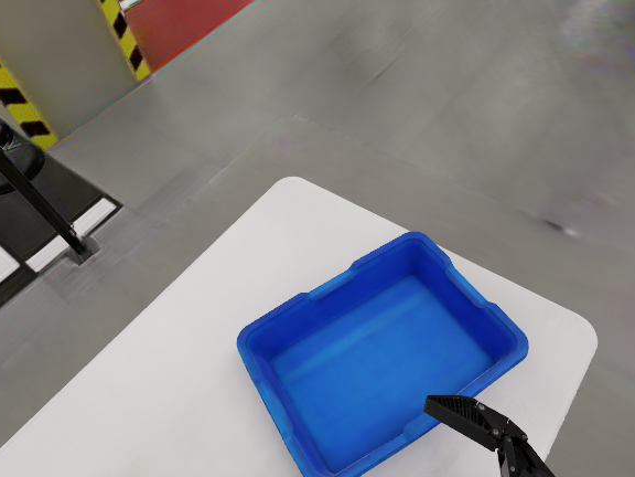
How far is the spot at pixel x=105, y=308 from where the picture was taken?
A) 1.7 m B) 1.1 m
=> A
Estimate the camera's range to the blue bin at x=321, y=347.
A) 0.7 m B) 0.5 m
=> A
Along the optical axis, what's the offset from the spot at pixel x=309, y=307 to the spot at pixel x=260, y=148?
A) 9.5 m B) 2.7 m C) 5.1 m D) 1.5 m
=> D
How far into the scene is the spot at pixel x=264, y=179, counting from the camera?
A) 2.0 m B) 3.6 m
=> A
nearer the camera? the spot at pixel x=266, y=161 or the spot at pixel x=355, y=473
A) the spot at pixel x=355, y=473 B) the spot at pixel x=266, y=161
=> A
The spot at pixel x=355, y=473 from the blue bin at x=321, y=347, distance?
A) 0.2 m B) 0.1 m
=> A
